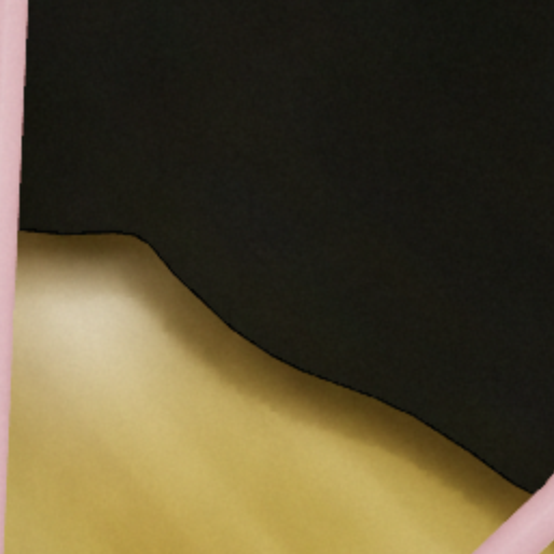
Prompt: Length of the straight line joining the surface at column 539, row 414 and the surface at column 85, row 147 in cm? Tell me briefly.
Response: ~7.6 centimeters

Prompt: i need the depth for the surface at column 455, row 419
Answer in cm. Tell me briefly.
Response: Estimated at 17.5 centimeters.

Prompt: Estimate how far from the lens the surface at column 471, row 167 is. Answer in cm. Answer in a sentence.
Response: The camera is 18.5 centimeters from the surface at column 471, row 167.

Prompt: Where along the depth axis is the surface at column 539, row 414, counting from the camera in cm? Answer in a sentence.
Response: It's about 17.7 centimeters away.

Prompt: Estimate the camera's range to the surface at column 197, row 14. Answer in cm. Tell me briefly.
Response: About 18.6 centimeters.

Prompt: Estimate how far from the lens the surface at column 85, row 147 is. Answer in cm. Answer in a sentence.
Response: I'd estimate 17.6 centimeters.

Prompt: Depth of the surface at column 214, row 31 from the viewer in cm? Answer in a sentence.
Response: It's about 18.5 centimeters away.

